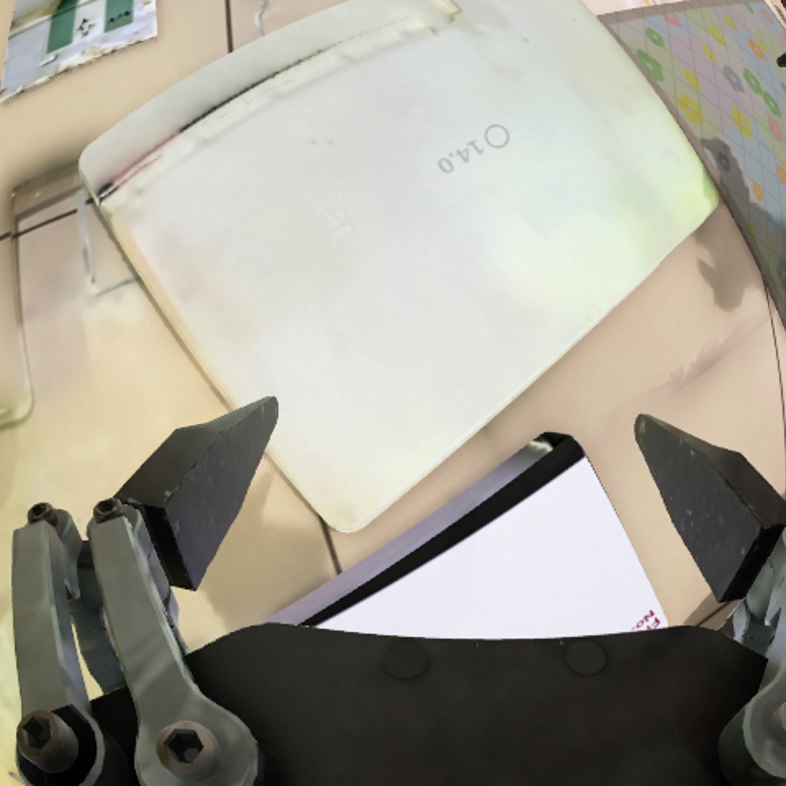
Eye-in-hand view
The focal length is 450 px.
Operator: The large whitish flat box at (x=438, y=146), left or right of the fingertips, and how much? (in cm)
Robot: left: 0.7
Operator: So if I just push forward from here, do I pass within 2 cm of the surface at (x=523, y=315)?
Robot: no
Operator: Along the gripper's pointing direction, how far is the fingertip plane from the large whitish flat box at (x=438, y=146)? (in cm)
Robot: 13.3
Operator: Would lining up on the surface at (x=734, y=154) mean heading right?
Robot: yes
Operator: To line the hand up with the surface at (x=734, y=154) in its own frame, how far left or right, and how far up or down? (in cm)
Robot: right: 27.1 / up: 12.9
